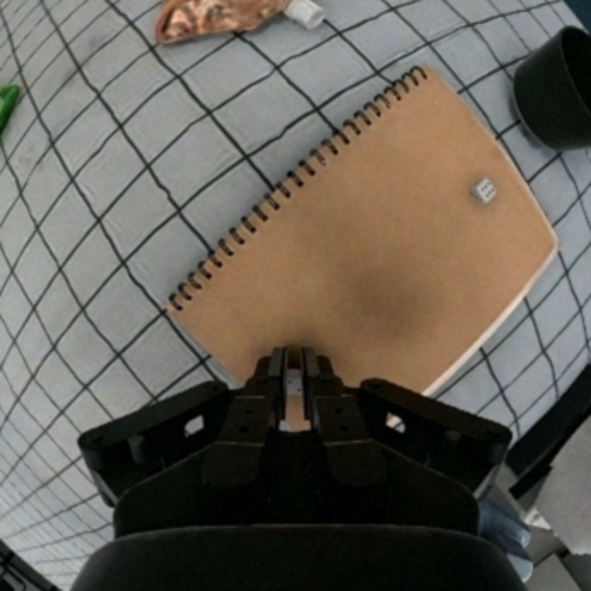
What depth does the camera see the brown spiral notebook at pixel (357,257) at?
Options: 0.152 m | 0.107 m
0.152 m
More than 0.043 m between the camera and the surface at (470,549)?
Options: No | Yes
No
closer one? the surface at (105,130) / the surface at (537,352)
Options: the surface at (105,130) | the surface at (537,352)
the surface at (105,130)
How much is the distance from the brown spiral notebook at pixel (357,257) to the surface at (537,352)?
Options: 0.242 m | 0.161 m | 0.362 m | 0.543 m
0.161 m
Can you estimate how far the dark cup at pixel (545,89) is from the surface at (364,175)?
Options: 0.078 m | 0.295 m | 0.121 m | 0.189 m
0.121 m
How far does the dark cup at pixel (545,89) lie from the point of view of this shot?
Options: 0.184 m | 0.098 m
0.098 m
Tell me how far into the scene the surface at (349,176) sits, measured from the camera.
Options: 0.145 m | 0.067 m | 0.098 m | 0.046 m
0.145 m
